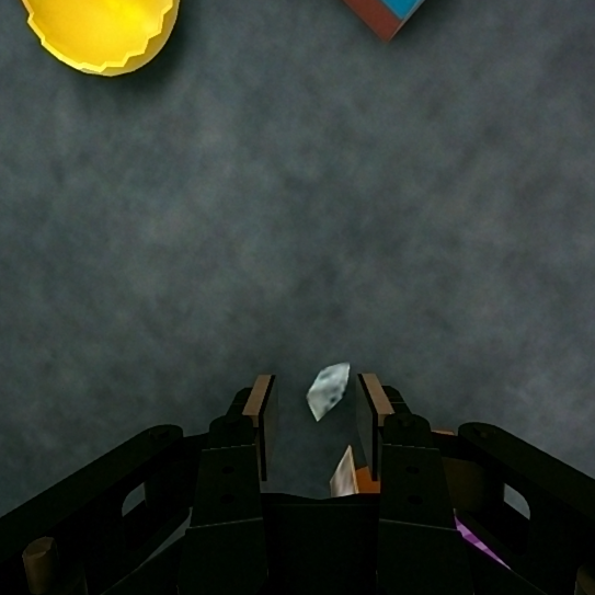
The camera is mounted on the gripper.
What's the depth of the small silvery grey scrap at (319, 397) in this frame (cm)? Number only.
15.8
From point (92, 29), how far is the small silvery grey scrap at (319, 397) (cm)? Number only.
15.5
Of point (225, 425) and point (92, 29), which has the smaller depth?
point (225, 425)
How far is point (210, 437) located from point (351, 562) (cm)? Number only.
5.0
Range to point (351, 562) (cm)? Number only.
6.2
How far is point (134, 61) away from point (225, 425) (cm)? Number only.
11.3
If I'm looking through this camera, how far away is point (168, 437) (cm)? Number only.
10.2
